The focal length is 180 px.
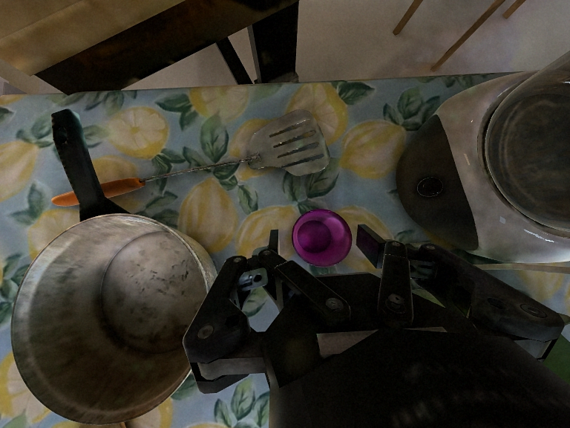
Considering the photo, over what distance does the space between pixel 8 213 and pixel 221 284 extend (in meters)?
0.32

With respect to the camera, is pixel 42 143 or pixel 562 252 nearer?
pixel 562 252

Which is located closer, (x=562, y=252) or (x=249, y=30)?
(x=562, y=252)

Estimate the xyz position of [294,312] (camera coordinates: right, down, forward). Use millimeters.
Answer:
(4, 42, 76)

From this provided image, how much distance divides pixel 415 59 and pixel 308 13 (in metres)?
0.71

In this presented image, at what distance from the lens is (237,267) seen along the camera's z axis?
10.5 cm

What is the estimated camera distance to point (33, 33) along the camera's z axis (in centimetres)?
16.7

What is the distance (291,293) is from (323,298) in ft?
0.10

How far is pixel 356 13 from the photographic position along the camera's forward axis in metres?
1.08

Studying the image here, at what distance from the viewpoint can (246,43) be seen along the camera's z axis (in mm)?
1069

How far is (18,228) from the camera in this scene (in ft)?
0.68

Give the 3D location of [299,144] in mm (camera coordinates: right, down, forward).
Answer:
(15, -72, 183)

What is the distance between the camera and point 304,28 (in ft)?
3.53

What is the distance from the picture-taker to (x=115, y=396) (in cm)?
15.2

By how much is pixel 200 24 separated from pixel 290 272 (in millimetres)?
322

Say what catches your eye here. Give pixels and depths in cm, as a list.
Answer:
- chair [481,18]: 85.1 cm
- purple cup [316,236]: 20.2 cm
- spatula [262,143]: 20.0 cm
- grey pan [105,313]: 19.5 cm

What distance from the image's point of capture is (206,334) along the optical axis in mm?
66

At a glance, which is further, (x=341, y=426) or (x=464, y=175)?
(x=464, y=175)
